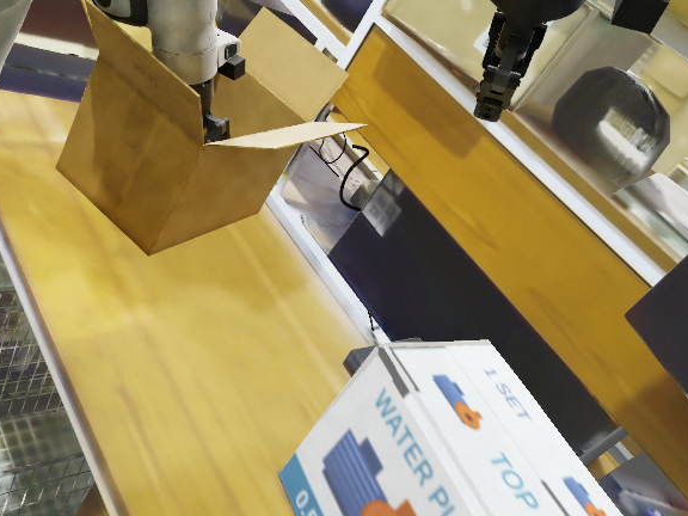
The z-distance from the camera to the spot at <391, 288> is 116.0 centimetres.
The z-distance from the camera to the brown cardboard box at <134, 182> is 96.7 centimetres.
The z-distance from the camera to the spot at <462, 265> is 106.6 centimetres.
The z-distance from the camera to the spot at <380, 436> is 69.3 centimetres.
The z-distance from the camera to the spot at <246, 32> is 119.2 centimetres.
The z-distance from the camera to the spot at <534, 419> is 74.5 centimetres.
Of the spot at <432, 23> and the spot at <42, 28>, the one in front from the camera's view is the spot at <432, 23>.
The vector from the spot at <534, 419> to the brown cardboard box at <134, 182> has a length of 63.8 centimetres.
